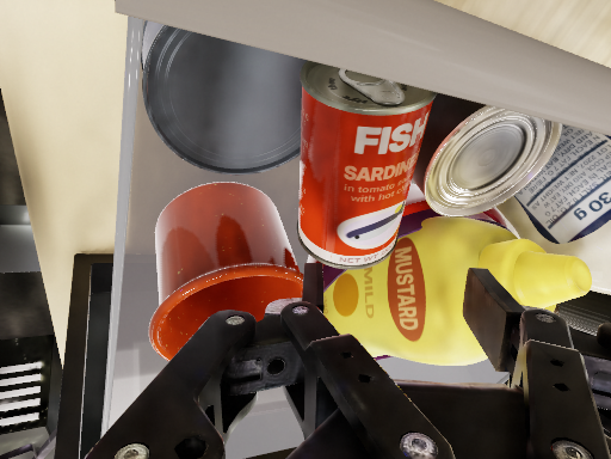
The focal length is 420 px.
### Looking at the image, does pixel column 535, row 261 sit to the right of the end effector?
Yes

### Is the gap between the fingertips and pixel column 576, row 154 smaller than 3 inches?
No

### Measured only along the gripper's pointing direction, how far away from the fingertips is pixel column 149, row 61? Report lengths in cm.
1 centimetre

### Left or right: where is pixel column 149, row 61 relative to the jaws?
Left

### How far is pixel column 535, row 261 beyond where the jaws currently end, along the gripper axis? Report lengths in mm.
12 millimetres

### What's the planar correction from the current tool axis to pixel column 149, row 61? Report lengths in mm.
Left: 95 millimetres, up: 86 millimetres

